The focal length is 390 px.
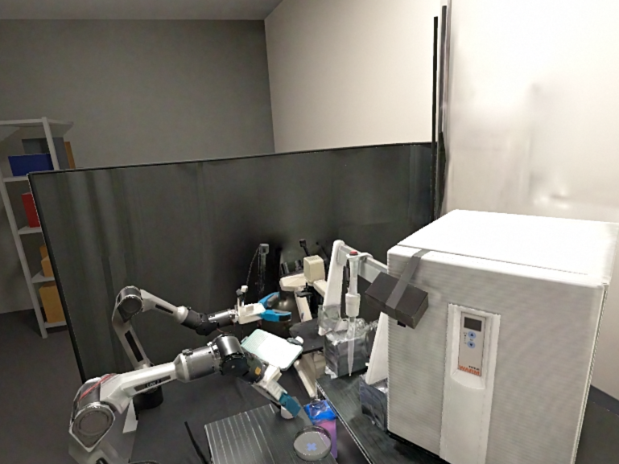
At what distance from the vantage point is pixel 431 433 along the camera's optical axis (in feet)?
2.574

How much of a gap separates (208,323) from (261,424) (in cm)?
43.7

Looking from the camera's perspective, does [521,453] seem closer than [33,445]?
Yes

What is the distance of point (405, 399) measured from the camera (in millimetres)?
807

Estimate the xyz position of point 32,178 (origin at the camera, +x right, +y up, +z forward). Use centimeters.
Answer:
(-106.2, 19.7, 147.1)

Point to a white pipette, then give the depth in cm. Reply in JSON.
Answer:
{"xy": [351, 297], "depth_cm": 99.3}

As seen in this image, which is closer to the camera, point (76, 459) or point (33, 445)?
point (76, 459)

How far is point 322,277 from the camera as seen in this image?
1.261 meters

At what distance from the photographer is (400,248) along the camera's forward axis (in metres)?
0.761

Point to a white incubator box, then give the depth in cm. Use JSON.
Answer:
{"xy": [530, 307], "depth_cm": 61.0}

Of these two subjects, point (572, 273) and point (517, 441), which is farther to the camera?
point (517, 441)

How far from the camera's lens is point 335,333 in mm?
1111

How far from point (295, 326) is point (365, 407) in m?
0.479

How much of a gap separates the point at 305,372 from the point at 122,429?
625 mm

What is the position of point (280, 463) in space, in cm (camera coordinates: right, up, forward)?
(-6.5, -51.6, 83.6)

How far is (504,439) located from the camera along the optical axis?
691 millimetres

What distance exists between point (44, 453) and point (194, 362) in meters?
2.012

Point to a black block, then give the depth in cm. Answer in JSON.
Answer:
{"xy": [408, 301], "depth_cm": 67.9}

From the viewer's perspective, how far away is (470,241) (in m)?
0.760

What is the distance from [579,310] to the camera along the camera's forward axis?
1.877 ft
